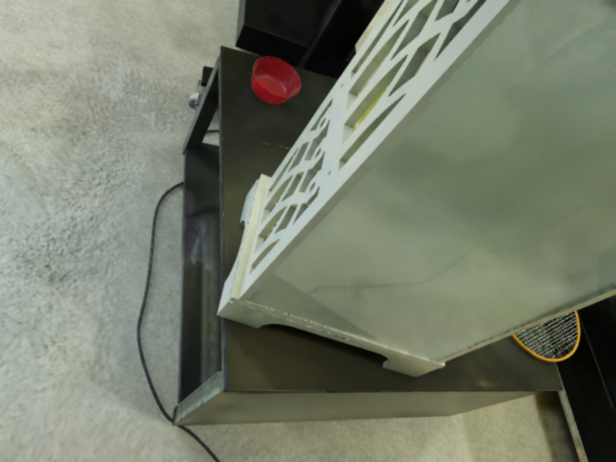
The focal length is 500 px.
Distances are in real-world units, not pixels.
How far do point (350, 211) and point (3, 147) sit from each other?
42.11 inches

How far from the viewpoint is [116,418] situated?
1.085m

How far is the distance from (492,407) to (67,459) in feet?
3.842

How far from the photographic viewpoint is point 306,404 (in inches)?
40.62

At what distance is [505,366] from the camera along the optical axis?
110.8 centimetres

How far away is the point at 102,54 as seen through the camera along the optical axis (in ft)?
4.996

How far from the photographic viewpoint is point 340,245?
636 millimetres

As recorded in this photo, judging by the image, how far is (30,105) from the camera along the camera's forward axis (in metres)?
1.339

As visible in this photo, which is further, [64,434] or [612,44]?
[64,434]

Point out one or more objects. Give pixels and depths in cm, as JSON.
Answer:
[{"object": "orange badminton racket", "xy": [578, 330], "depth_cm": 127.0}, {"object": "red bowl", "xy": [276, 78], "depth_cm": 121.1}]

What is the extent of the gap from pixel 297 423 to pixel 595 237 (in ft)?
2.987

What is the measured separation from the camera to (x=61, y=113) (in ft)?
4.487

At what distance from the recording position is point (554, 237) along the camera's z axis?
56.7 cm

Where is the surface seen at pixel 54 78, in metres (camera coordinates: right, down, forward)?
(-0.709, -0.428, 1.411)

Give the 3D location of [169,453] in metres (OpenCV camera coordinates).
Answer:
(-0.302, 0.486, 1.098)

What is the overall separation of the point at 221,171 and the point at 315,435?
0.703 m

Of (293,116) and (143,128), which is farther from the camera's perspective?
(143,128)

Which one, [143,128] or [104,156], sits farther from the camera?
[143,128]
